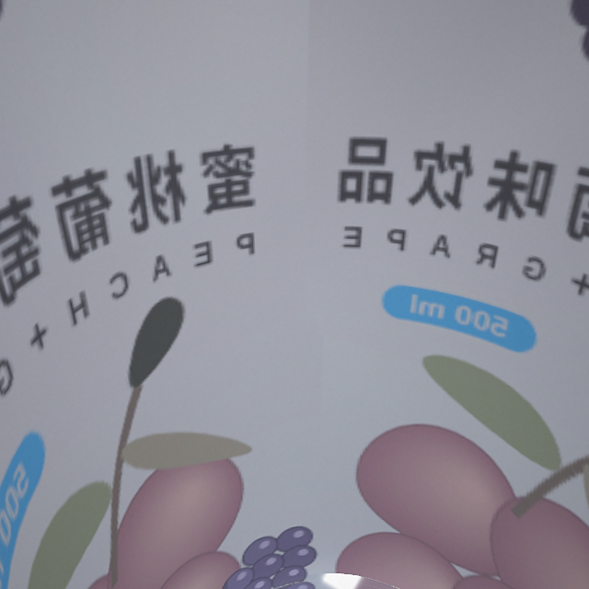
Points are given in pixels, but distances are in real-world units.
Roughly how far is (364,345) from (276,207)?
0.027m

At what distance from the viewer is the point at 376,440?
0.094m

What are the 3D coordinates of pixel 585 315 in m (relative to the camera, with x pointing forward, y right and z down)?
(0.064, 0.035, 0.002)

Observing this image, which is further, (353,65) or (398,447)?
(398,447)

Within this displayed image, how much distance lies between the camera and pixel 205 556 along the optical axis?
0.307 feet

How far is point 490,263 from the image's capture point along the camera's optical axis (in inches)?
2.82

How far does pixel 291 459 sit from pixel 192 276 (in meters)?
0.042

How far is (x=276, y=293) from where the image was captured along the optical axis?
3.13 inches

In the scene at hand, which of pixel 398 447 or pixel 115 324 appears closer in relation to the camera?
pixel 115 324

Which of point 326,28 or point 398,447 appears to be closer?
point 326,28

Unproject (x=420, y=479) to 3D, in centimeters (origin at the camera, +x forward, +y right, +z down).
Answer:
(9.4, 2.2, 3.3)

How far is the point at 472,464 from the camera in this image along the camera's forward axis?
8.6 cm

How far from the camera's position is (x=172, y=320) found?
72 mm

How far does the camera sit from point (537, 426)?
0.244ft

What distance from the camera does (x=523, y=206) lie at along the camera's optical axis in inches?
2.60

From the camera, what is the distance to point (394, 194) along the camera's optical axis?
0.073m

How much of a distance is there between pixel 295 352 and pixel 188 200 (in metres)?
0.031

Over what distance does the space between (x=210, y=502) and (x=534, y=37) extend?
8.1 cm

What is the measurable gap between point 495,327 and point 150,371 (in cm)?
4.8

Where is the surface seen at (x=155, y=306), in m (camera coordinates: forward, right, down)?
(0.069, -0.018, 0.002)
